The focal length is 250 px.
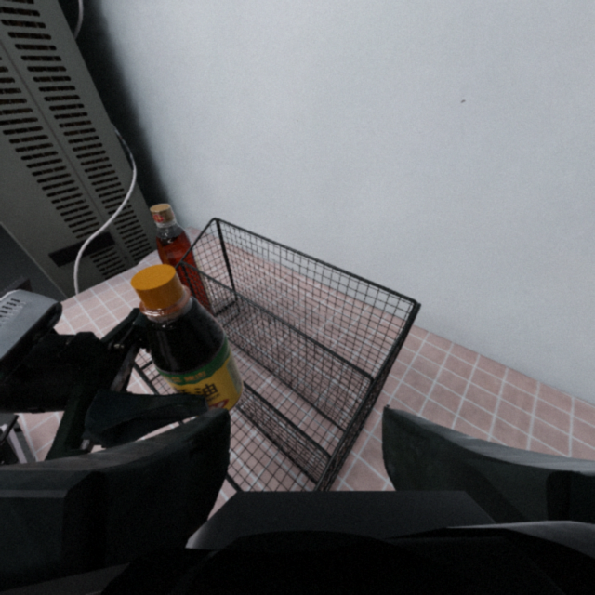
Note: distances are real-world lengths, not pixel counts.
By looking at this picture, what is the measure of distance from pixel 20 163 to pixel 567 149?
1008 millimetres

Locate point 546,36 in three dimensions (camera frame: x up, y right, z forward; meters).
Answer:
(0.266, 0.254, 0.252)

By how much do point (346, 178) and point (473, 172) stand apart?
20.0 cm

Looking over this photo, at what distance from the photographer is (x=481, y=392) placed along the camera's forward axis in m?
0.435

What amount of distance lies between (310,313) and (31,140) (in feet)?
2.538

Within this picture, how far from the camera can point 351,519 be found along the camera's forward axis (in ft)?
0.045

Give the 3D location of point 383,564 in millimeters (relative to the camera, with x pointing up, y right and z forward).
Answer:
(-14, 4, 13)

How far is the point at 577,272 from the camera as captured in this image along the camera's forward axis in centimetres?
33.7

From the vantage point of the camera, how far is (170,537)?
0.168ft

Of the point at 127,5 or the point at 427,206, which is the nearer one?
the point at 427,206

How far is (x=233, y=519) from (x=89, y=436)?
0.222m

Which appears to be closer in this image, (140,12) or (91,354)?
(91,354)

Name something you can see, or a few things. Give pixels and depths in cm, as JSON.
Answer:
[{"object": "small seasoning bottle", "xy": [178, 337], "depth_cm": 16.2}, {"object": "black wire rack", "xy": [330, 464], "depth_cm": 22.9}]

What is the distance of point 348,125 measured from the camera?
1.349ft

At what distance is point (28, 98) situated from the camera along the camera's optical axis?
547 millimetres

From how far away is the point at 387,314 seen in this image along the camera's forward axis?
57.6 cm

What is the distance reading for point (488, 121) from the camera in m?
0.310
